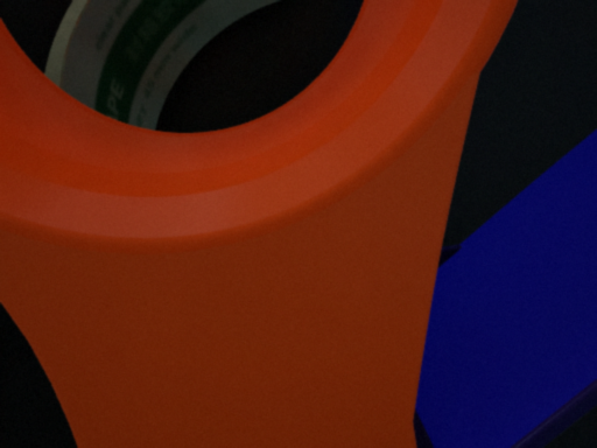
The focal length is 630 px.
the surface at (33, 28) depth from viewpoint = 0.176 m
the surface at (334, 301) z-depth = 0.070 m
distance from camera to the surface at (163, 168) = 0.079 m
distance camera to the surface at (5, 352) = 0.205 m
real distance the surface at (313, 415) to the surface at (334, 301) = 0.014 m
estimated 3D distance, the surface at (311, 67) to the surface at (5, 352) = 0.135 m
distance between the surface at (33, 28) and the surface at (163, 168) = 0.122 m
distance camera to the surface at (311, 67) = 0.189 m
